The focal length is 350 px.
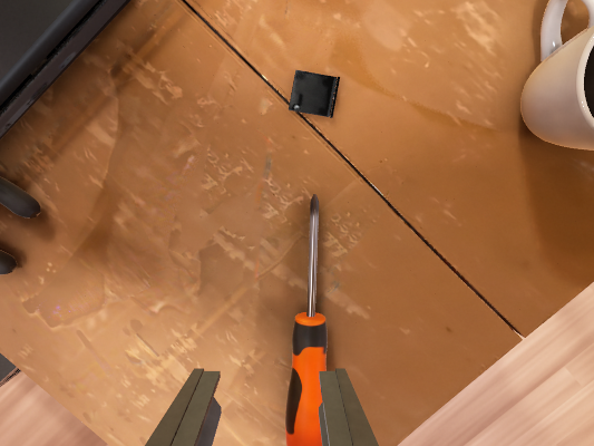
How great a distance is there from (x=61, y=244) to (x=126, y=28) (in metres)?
0.140

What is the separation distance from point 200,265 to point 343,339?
0.107m

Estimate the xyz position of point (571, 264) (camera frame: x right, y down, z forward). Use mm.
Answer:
(177, 27, 232)

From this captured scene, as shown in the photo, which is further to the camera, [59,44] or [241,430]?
[241,430]

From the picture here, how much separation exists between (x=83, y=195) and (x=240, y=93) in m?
0.118

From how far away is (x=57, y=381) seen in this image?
0.776ft

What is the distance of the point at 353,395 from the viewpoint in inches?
5.60

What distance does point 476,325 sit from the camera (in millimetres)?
236

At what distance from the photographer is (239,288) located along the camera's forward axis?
0.230m

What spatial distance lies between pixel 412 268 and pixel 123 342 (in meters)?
0.198

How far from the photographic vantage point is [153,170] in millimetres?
218

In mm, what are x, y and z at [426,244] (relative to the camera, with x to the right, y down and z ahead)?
(83, 14, 229)

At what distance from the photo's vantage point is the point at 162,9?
20.6 centimetres

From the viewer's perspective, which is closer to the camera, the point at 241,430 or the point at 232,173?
the point at 232,173

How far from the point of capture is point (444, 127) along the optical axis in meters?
0.218

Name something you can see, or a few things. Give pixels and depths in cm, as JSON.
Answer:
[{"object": "black side cutters", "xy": [23, 209], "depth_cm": 20.6}, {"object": "orange black screwdriver", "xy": [307, 323], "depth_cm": 21.4}]

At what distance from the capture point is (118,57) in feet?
0.685

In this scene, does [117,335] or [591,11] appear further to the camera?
[117,335]
